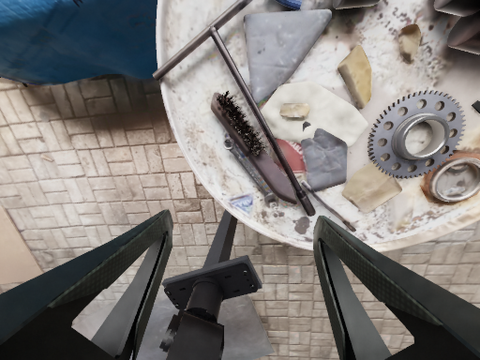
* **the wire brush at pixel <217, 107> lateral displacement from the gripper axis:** 1.5 in to the left.
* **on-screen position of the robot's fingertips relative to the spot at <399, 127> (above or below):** Below.
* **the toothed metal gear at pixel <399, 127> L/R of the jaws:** Right.
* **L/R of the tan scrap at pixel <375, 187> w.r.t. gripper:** Right.
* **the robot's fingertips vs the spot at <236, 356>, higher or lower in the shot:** Higher.
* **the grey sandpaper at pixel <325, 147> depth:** 9.9 in.
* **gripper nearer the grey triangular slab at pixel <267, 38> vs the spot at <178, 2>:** The grey triangular slab.
